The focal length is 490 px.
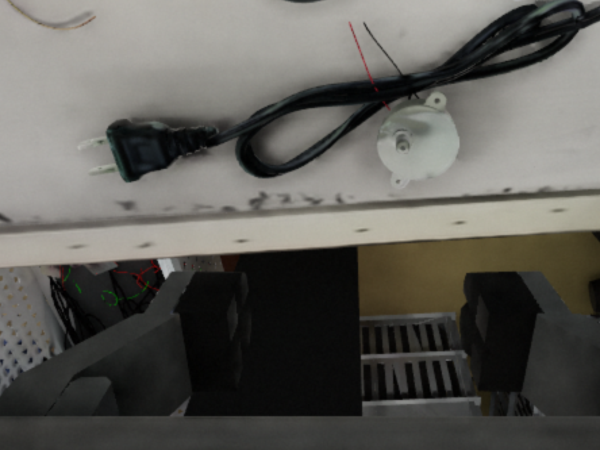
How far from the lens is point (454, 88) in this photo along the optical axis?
0.216m

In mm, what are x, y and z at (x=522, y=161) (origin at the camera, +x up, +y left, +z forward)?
(31, -109, 230)

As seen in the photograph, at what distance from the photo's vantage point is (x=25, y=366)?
32.97 inches

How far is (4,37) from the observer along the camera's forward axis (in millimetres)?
224

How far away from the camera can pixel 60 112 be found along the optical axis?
240 mm

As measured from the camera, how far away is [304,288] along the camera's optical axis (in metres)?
0.530

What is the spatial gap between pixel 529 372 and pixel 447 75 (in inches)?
5.78

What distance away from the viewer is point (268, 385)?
415 millimetres

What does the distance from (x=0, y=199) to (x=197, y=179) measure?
105 mm

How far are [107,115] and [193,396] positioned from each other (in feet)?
0.837

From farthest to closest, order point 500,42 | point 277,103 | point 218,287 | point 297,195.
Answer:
point 297,195, point 277,103, point 500,42, point 218,287

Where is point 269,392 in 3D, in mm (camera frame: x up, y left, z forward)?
(-139, 24, 409)

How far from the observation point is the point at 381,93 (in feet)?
0.687

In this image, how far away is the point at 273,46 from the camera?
215 mm

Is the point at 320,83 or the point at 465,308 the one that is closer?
the point at 465,308

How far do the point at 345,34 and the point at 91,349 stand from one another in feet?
0.571

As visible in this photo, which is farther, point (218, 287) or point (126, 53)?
point (126, 53)

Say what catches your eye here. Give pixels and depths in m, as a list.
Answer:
- small white round motor (415, 137): 0.201 m
- black power cord (141, 146): 0.227 m
